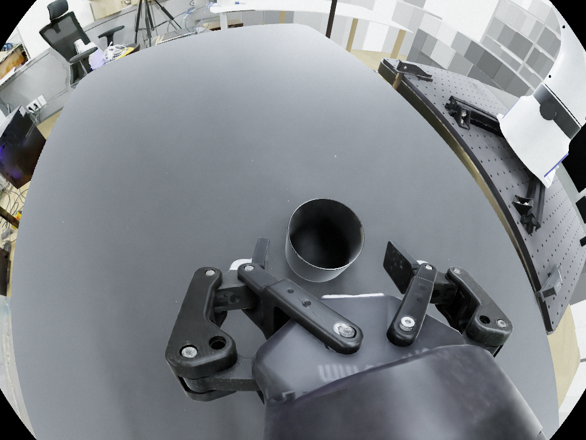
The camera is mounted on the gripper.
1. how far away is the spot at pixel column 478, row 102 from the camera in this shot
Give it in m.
The depth is 0.419m.
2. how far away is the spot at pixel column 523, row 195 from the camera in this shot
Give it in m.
The depth is 0.278m.
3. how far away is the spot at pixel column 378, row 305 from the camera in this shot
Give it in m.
The depth is 0.090m.
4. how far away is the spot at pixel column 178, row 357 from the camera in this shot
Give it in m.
The depth is 0.057m.
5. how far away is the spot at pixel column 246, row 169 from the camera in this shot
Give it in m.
The depth is 0.241m.
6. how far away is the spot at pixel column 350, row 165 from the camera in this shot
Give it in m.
The depth is 0.257m.
